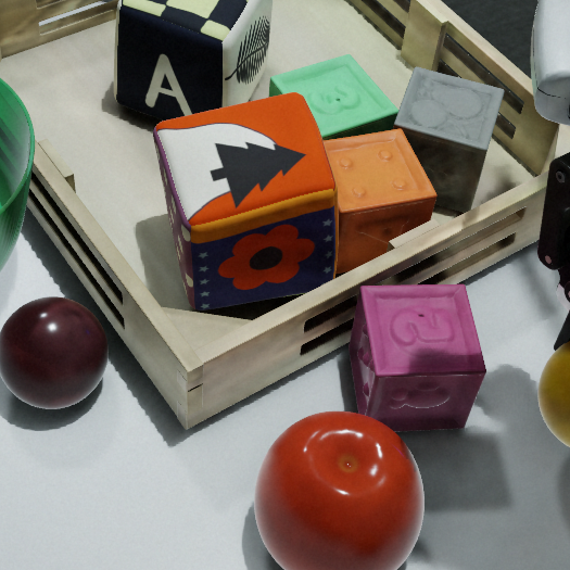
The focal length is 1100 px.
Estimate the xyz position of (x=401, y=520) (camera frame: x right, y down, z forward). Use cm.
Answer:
(4.9, 10.0, 46.6)

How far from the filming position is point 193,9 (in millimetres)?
618

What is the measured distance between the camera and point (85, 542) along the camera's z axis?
508mm

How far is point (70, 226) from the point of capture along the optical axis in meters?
0.579

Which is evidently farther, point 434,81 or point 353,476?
point 434,81

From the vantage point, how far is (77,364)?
0.524 meters

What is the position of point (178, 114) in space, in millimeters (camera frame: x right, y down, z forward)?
(-64, -102, 659)

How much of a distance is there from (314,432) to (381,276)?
110mm

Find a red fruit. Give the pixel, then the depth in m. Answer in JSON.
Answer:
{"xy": [338, 491], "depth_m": 0.457}

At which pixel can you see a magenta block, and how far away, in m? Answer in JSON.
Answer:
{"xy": [434, 326], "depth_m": 0.534}

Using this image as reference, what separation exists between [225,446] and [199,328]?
65 mm

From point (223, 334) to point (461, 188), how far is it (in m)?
0.193

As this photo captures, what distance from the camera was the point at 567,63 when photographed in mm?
352

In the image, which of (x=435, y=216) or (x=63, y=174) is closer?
(x=63, y=174)

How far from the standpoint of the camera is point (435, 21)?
0.681 meters

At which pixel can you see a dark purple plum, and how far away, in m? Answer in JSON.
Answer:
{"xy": [63, 366], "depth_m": 0.520}

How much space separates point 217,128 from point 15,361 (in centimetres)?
15.3

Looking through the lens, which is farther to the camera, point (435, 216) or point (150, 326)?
point (435, 216)

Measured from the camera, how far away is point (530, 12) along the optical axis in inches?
77.26

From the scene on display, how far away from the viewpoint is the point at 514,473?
1.791ft
